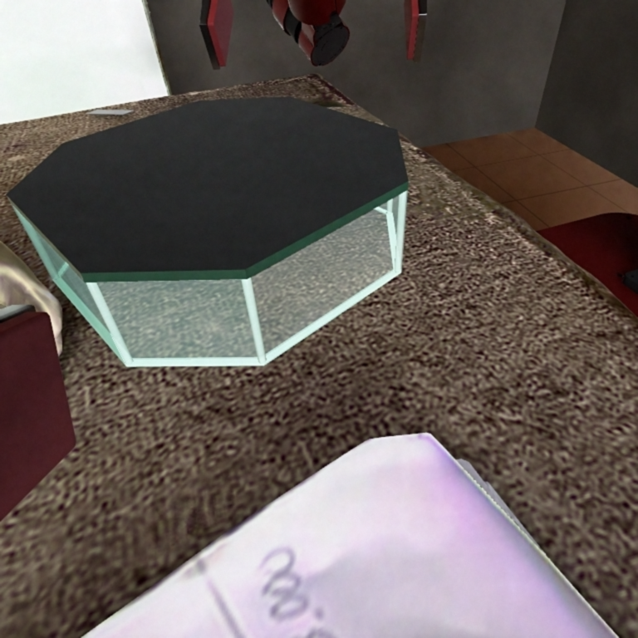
1. you're the gripper. is the octagonal container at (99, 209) less than 5 centimetres from your fingertips? Answer yes or no.
no
2. how far do I still have to push forward to be even with the point at (237, 489)
In centimeters, please. Roughly is fine. Say it as you would aloud.
four centimetres
3. Lateral shift needed to align the end effector with the point at (265, 179) (centimeters)? Roughly is fine. Say it as you would aloud.
three centimetres left
4. How far are the pincers' tips from the point at (286, 143) (centimeters)? Roughly is fine. Say it as you would aloud.
fifteen centimetres
5. the depth at the point at (265, 179) (centimeters)? Roughly is fine. Say it as you would aloud.
seventeen centimetres
